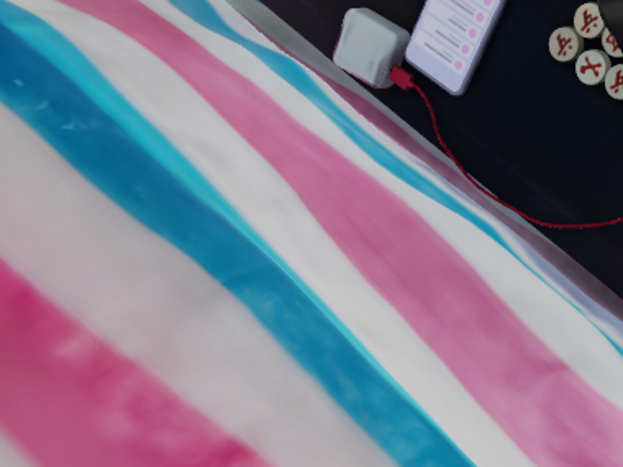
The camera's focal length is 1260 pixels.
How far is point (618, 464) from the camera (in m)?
0.795
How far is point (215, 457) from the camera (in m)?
0.651
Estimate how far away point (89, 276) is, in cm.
71.6
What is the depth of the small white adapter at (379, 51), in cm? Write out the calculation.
Physical size ≈ 6.2 cm
Endpoints: (339, 34), (403, 62)
Size in pixels = sqrt((403 - 339)^2 + (62 - 34)^2) = 70 px
Depth = focal length * physical size / size in pixels = 1260 * 6.2 / 70 = 111.6 cm
